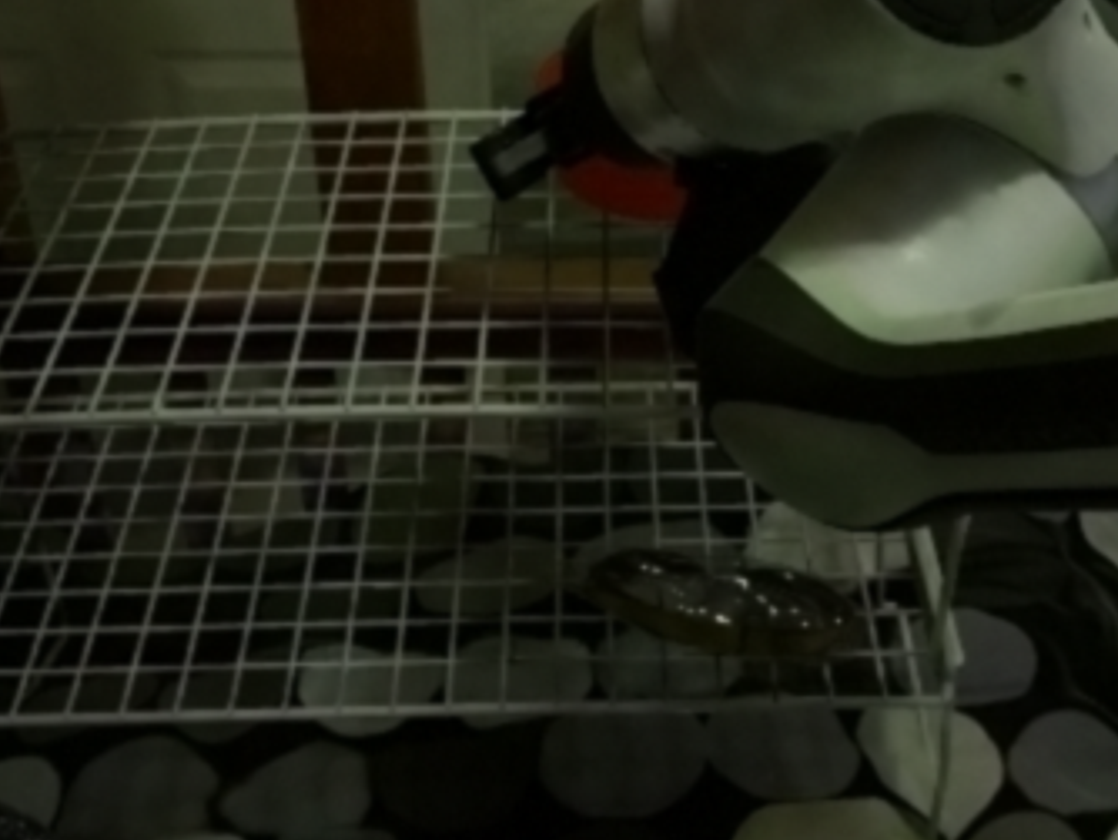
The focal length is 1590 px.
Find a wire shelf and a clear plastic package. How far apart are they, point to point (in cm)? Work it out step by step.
Wire shelf: at (299, 122), depth ≈ 85.2 cm
Clear plastic package: at (744, 610), depth ≈ 78.3 cm
Offset in the image plane ≈ 34.2 cm
Depth offset = 85.2 − 78.3 = 6.9 cm
Total distance = √(offset in the image plane² + depth offset²) = √(34.2² + 6.9²) = 34.9 cm
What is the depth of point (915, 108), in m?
0.485
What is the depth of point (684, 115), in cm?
53.8
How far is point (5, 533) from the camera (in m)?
1.243
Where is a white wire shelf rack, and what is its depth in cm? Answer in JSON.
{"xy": [928, 597], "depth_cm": 80.5}
